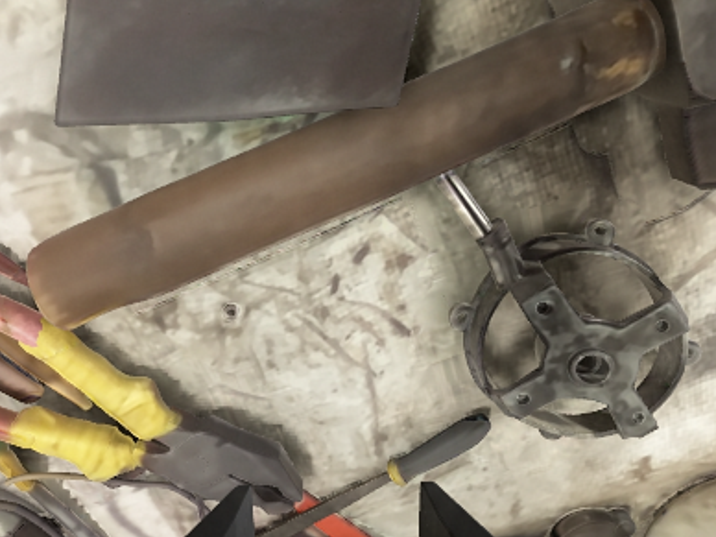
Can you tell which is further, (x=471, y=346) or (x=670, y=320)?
(x=471, y=346)

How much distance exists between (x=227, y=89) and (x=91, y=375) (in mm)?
140

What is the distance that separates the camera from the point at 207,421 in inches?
9.36

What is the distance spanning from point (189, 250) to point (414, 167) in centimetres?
8.3

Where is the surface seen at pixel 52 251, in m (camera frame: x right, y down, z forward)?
(-0.109, -0.006, 0.174)

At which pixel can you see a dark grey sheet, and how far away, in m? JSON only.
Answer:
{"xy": [126, 21], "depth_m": 0.169}

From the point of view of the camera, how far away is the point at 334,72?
0.540 ft

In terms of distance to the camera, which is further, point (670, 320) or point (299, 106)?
point (670, 320)

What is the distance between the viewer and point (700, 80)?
16.2 cm

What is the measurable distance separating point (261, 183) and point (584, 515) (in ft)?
0.824

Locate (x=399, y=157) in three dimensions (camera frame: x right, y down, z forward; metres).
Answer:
(0.013, -0.037, 0.168)

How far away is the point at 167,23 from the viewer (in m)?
0.168

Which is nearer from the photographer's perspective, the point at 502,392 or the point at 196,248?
the point at 196,248

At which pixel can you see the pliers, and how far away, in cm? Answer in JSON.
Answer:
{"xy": [187, 453], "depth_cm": 23.5}

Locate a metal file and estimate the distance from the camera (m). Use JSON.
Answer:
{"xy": [469, 425], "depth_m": 0.250}

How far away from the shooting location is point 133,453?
0.763 feet

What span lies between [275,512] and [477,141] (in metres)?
0.200

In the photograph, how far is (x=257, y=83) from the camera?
0.551 feet

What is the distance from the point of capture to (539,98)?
0.165 m

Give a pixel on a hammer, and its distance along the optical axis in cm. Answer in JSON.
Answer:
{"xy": [709, 37], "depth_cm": 15.7}

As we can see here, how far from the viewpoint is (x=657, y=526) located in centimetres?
28.3
